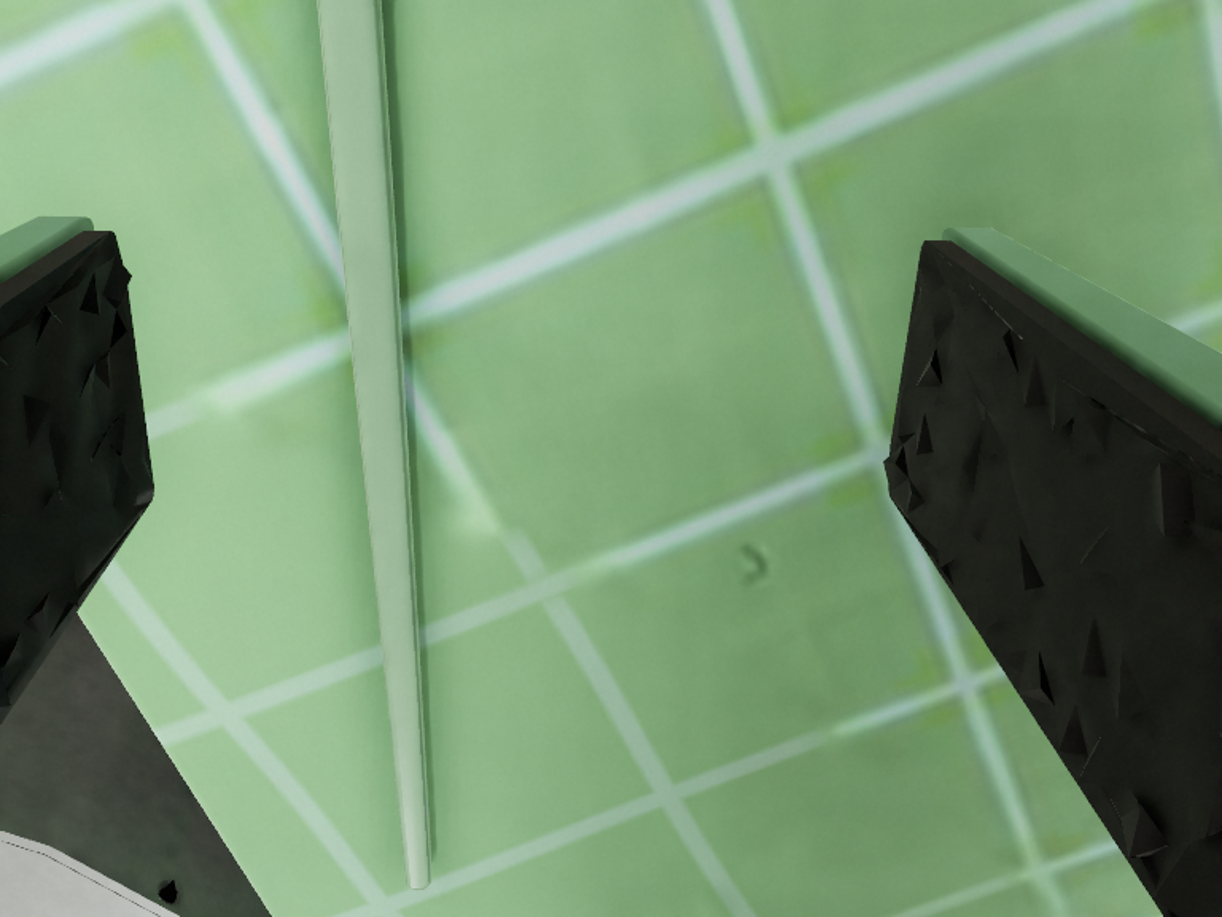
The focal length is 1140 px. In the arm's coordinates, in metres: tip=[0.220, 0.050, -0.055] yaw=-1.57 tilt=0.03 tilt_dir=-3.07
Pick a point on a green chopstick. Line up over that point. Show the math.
Green chopstick: pixel (365, 126)
Spot straight below the gripper: (528, 235)
Gap right in the image ≈ -0.017 m
Gap up in the image ≈ 0.013 m
Image right, in the arm's axes = (cos(yaw), sin(yaw)) = (cos(-1.57), sin(-1.57)) = (0.001, -1.000)
Image up, in the arm's axes = (-sin(yaw), cos(yaw)) = (1.000, 0.001)
Move = gap right * image right + gap up * image up = -0.017 * (0.001, -1.000) + 0.013 * (1.000, 0.001) = (0.013, 0.017) m
Goal = tip + move = (0.220, 0.050) + (0.013, 0.017) = (0.233, 0.067) m
Length of the move = sqrt(0.013^2 + 0.017^2) = 0.021 m
Already lined up (within 0.02 m)? 0.021 >= 0.02, so no
